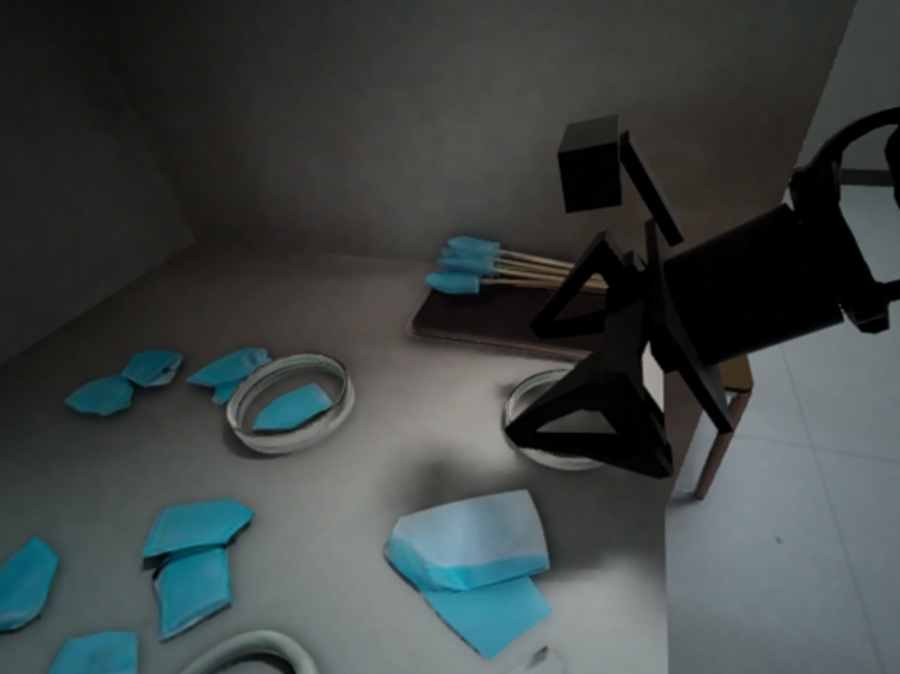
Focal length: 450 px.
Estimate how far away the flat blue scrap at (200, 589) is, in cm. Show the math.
Physical size ≈ 3.6 cm
Opposite edges: (157, 595), (230, 586)
Apparent size = √((230 − 157)² + (595 − 586)²) = 74 px
Depth = focal length × physical size / apparent size = 450 × 3.6 / 74 = 21.9 cm
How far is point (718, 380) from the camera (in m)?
0.21
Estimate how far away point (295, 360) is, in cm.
35.1
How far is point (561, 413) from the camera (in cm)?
20.5
